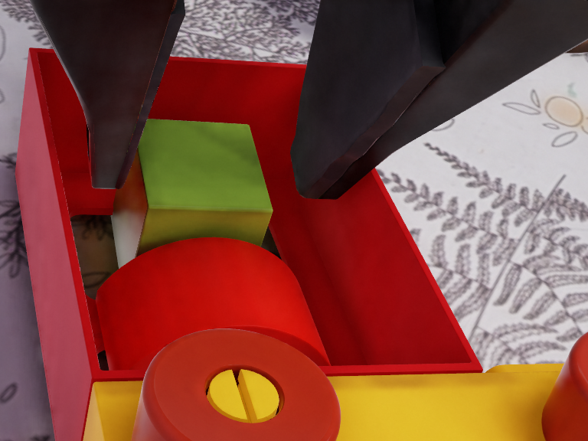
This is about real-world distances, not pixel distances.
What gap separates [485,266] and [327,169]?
0.224ft

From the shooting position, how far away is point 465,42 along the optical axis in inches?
7.66

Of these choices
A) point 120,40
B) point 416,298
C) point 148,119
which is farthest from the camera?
point 148,119

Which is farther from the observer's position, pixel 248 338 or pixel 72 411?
pixel 72 411

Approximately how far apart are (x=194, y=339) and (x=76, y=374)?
1.22 inches

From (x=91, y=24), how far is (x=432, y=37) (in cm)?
5.7

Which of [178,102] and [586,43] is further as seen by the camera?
[586,43]

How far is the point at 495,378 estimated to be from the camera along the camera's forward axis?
7.81 inches

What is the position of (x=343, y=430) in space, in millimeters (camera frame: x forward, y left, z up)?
(181, -7, -31)

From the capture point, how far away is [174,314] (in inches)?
8.62

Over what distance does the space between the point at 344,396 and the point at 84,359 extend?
0.130 feet

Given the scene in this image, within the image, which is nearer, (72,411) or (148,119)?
(72,411)

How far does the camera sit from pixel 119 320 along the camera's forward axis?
0.225 meters

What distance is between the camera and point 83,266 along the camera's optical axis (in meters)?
0.254

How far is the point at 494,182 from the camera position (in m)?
0.309

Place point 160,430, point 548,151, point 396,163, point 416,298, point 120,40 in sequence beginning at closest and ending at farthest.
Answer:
point 160,430
point 120,40
point 416,298
point 396,163
point 548,151

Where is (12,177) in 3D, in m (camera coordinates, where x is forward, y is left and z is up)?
(0.267, 0.061, 0.009)

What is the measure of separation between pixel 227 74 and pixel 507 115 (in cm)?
9.8

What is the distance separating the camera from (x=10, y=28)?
11.94 inches

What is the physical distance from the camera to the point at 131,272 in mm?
231

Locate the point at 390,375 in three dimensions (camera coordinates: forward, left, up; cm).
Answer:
(19.3, -1.5, -2.4)

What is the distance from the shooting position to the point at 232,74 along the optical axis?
0.265 metres

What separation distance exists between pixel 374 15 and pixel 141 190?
5.6 centimetres
